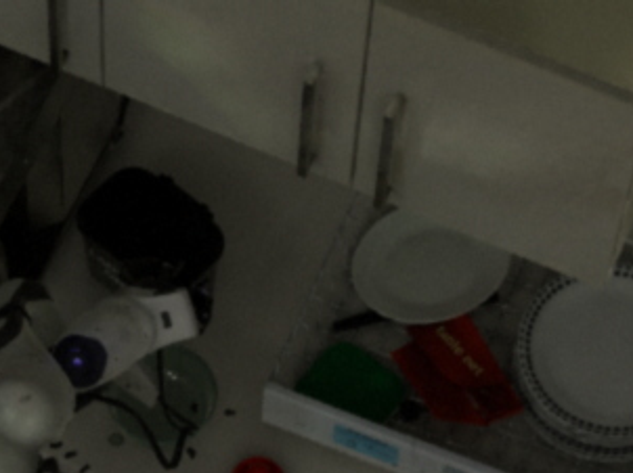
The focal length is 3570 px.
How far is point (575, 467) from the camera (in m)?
4.880
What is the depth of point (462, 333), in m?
4.868
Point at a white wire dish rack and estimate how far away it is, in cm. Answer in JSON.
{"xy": [411, 459], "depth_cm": 475.6}
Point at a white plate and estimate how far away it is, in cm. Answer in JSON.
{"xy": [600, 361], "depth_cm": 488.6}
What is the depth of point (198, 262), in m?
4.910
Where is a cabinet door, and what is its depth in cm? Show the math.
Position in the image: (462, 86)
Endpoints: (362, 95), (630, 190)
Apparent size = √((630 − 362)² + (190 − 95)²) = 284 px
Actual size ≈ 34.3 cm
Distance from the camera = focal length × actual size / apparent size = 3570 × 34.3 / 284 = 431.2 cm
